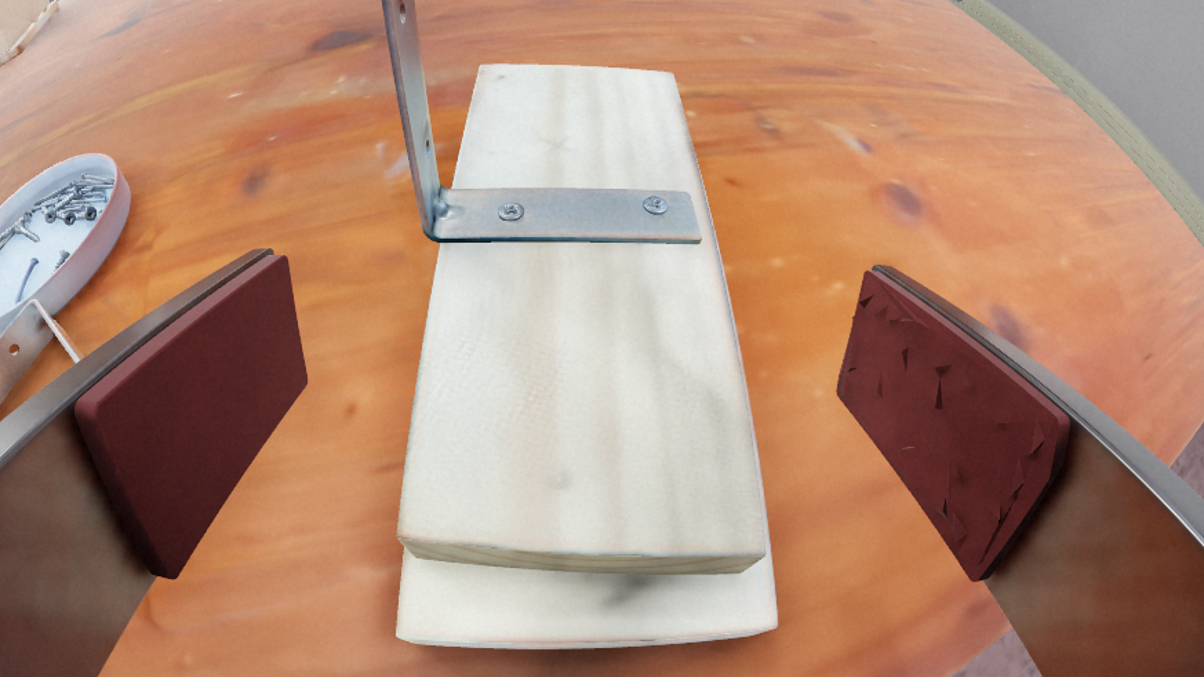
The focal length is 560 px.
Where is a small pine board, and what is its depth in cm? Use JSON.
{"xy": [560, 461], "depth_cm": 9.5}
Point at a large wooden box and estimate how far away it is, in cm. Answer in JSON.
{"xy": [14, 21], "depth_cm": 31.5}
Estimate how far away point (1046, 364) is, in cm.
14.9
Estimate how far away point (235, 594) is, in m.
0.105
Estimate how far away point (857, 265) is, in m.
0.169
